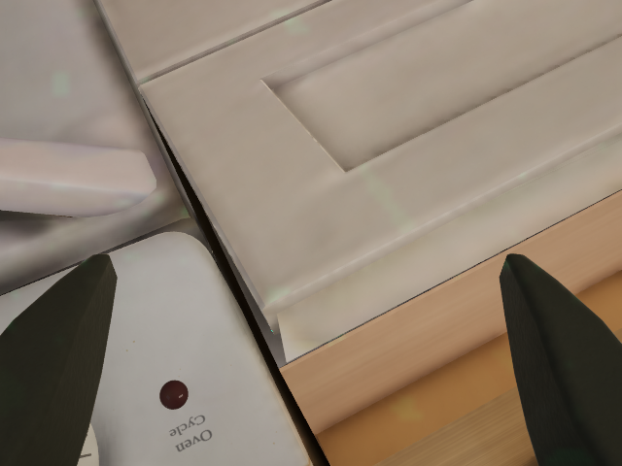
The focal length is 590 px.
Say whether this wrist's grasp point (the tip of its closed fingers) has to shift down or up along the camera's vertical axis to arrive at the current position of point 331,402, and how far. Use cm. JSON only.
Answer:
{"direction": "down", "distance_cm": 5.4}

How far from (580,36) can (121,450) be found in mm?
238

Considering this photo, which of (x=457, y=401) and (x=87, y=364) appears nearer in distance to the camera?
(x=87, y=364)

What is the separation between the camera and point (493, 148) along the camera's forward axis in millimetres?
209

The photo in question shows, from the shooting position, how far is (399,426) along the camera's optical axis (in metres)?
0.24

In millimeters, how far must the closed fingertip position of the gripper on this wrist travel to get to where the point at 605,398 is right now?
56

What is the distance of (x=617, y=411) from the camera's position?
0.295 ft

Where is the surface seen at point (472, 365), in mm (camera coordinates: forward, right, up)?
(255, 70, -58)

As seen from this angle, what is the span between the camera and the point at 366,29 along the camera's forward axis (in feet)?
0.86

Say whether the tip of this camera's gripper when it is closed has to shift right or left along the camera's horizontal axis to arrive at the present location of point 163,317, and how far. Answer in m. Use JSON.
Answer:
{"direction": "left", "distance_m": 0.049}

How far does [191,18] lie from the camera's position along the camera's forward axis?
0.29 meters

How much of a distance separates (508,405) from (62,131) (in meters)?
0.23

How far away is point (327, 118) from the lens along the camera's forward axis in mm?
244

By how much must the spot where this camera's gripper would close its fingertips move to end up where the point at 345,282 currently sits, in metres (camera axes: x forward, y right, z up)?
(0.076, 0.012, -0.003)

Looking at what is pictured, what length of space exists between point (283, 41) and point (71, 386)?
0.20 metres

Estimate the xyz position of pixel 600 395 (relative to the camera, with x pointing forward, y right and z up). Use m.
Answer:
(0.092, 0.045, -0.025)

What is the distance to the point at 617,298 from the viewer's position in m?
0.26

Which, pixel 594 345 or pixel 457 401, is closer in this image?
pixel 594 345

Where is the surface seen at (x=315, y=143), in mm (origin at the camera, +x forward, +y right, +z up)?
(225, 2, 34)

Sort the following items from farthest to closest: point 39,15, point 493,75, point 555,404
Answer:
point 39,15 > point 493,75 > point 555,404

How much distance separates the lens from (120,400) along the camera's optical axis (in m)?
0.19

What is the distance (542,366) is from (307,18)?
21.7 centimetres

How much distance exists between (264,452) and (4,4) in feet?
0.99

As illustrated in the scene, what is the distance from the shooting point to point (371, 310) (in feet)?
0.66

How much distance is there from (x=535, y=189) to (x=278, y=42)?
0.13 meters

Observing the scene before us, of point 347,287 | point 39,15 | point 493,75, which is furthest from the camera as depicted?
point 39,15

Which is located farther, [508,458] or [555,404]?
[508,458]
